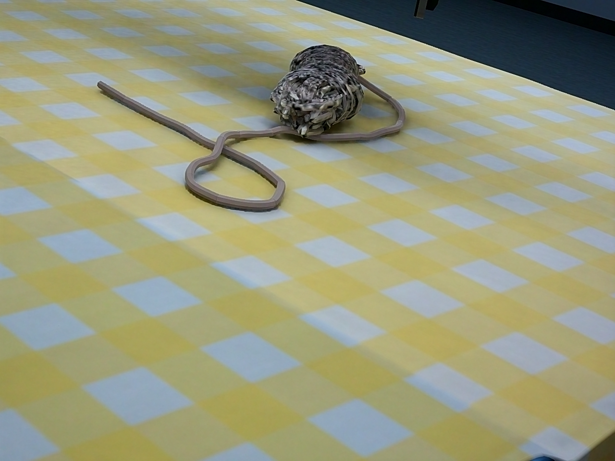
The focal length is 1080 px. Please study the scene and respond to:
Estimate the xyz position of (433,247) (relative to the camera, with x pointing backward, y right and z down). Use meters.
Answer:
(-0.556, 0.065, 0.009)

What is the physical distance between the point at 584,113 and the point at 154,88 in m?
0.372

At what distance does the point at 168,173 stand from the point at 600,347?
0.249 meters

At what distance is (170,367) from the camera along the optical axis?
1.306ft

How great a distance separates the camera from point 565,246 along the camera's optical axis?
1.943ft

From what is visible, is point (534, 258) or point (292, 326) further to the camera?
point (534, 258)

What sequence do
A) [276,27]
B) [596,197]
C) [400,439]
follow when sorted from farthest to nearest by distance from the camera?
1. [276,27]
2. [596,197]
3. [400,439]

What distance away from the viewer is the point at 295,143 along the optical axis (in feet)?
2.237

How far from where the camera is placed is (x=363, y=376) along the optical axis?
0.417 meters

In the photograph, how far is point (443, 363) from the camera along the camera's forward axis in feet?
1.440

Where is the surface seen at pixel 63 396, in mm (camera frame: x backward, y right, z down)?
(-368, -83, 57)

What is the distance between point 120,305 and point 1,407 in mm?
90

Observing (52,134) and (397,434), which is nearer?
(397,434)

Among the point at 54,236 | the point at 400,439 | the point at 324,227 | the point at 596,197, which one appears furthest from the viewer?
the point at 596,197

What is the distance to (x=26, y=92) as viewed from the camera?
0.681 meters

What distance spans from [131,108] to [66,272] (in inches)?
10.01

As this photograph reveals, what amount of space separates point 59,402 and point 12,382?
0.78 inches

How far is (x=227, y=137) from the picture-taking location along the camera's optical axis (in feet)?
2.118

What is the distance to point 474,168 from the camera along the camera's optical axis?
27.50 inches

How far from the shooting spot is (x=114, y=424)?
0.357 metres

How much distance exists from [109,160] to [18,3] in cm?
38.0

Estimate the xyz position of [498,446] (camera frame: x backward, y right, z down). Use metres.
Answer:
(-0.386, 0.069, 0.078)

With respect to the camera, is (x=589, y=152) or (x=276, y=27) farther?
(x=276, y=27)
